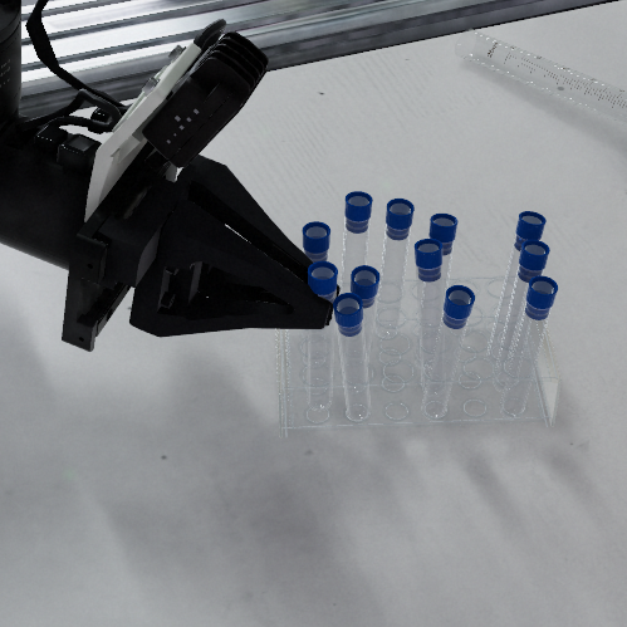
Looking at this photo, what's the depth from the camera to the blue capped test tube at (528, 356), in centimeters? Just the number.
61.7
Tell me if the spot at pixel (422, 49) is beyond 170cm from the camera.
No.
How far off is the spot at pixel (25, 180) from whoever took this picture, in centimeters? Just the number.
58.3
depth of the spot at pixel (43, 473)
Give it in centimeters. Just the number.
63.1
